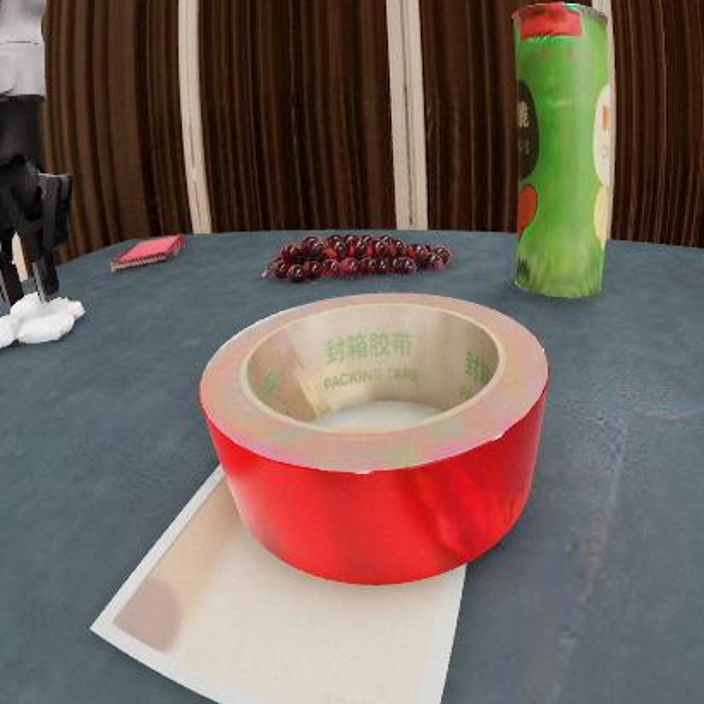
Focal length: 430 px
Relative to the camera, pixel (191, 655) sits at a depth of 8.8 centimeters.
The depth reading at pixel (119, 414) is 19.7 centimeters.
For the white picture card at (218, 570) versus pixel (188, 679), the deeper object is the white picture card at (218, 570).
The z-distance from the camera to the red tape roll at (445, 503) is 9.2 centimeters.
